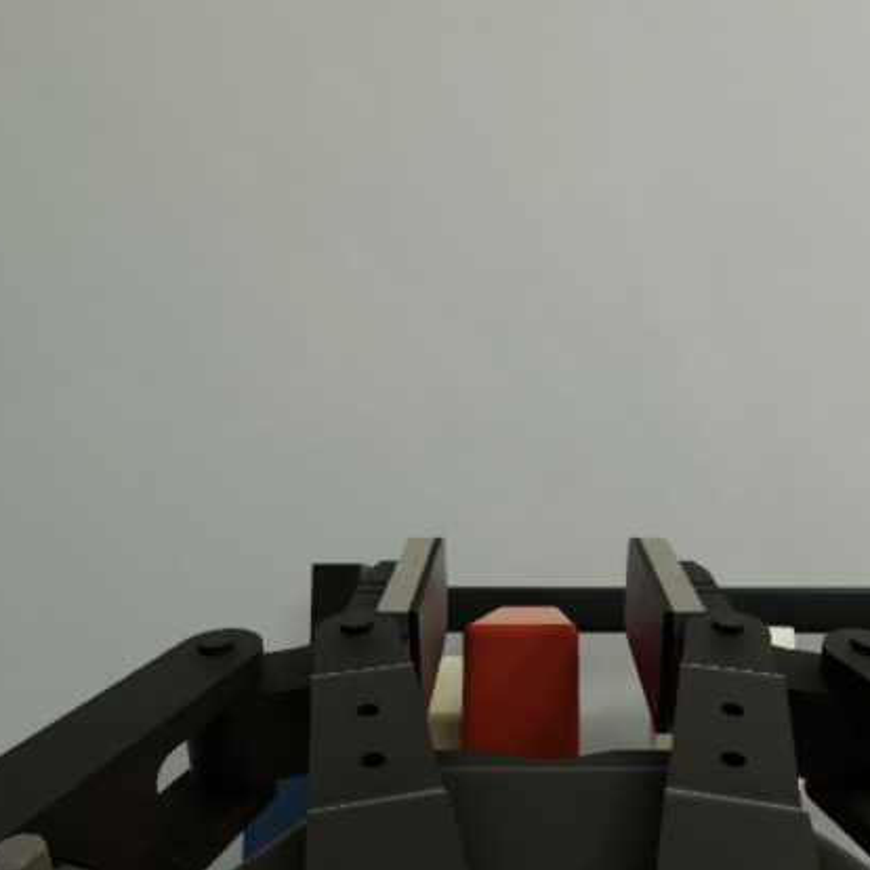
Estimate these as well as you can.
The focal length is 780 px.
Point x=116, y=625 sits 39.4 cm from the camera.
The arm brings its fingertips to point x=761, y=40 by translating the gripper 12.3 cm right, 16.9 cm up and 32.3 cm forward.
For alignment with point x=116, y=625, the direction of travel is left.
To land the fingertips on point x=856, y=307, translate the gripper 16.5 cm right, 3.7 cm up and 26.1 cm forward.
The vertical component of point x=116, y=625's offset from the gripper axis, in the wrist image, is 11.5 cm down.
